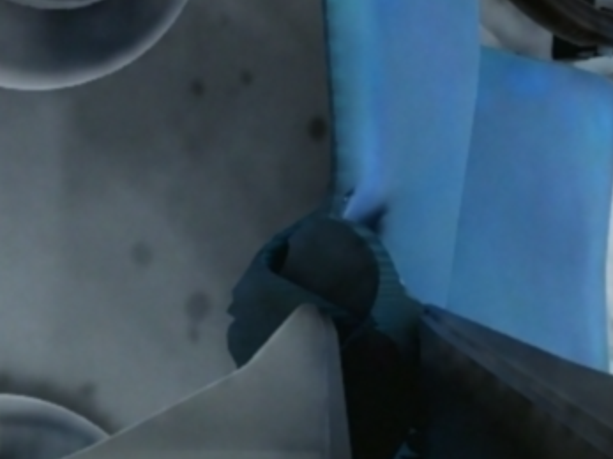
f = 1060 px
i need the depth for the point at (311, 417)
It's 2.2 in away.
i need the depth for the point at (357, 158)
It's 4.3 in away.
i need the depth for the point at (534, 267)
It's 6.7 in away.
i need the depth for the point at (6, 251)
It's 5.4 in away.
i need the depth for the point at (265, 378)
It's 2.6 in away.
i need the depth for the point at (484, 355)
It's 3.0 in away.
